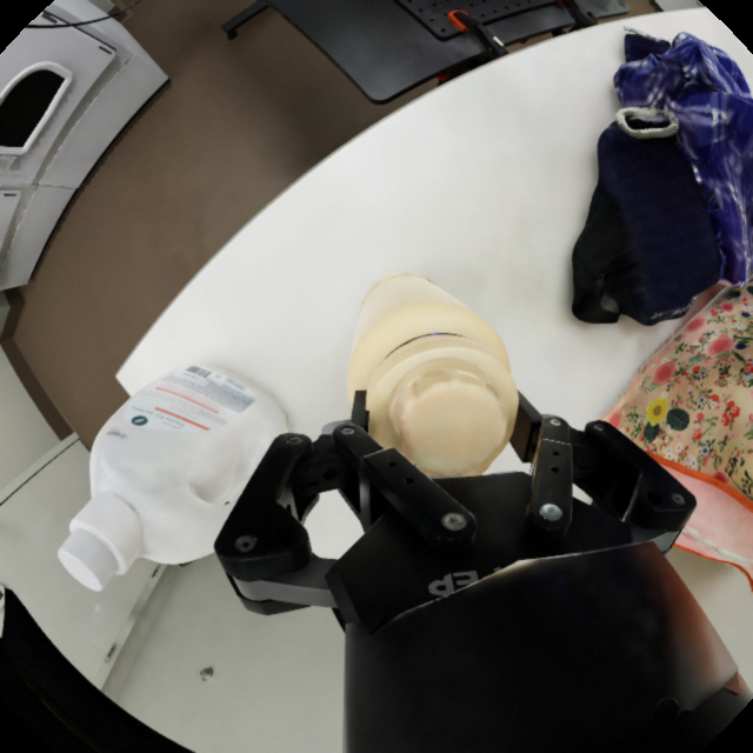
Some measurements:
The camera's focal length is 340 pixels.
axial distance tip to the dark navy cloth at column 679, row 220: 125 mm
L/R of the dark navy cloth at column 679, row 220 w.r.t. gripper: right
